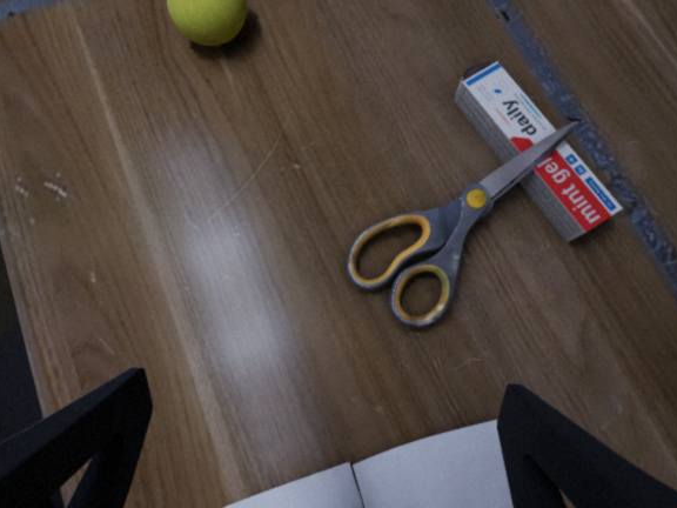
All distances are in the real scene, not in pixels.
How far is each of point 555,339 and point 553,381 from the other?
0.099ft

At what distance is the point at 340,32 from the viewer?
402 millimetres

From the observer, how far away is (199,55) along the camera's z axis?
39.3 cm

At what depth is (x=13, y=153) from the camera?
367 mm

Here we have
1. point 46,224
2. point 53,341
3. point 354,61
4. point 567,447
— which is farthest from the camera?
point 354,61

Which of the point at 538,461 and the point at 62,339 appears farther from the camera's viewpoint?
the point at 62,339

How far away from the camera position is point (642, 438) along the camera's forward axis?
324 millimetres

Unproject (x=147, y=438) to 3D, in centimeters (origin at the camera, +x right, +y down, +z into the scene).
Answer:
(-13.5, 13.0, 31.5)

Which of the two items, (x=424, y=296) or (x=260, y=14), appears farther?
(x=260, y=14)

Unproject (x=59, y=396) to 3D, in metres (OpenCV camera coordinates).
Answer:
(-0.203, 0.104, 0.320)

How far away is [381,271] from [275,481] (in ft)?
0.546

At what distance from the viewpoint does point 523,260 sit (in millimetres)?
353

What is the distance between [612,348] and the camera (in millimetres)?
338

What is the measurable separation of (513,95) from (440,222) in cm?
11.8

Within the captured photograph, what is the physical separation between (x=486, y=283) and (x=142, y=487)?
0.935 feet

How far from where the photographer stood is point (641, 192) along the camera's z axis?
369mm

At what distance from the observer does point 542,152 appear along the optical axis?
0.341 m
